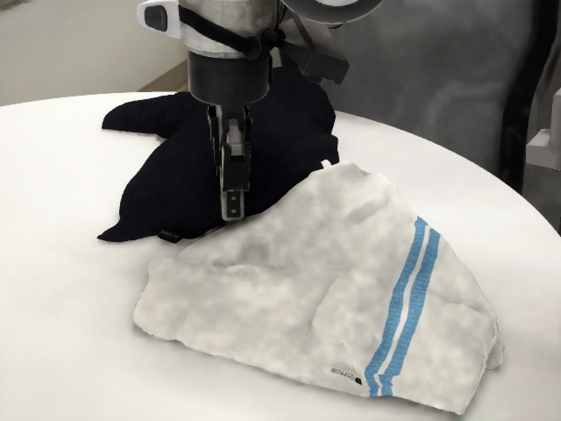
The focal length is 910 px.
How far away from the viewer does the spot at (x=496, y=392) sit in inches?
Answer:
27.7
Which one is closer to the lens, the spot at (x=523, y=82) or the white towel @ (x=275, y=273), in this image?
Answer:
white towel @ (x=275, y=273)
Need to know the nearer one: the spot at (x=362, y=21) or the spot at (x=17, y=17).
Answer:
spot at (x=362, y=21)
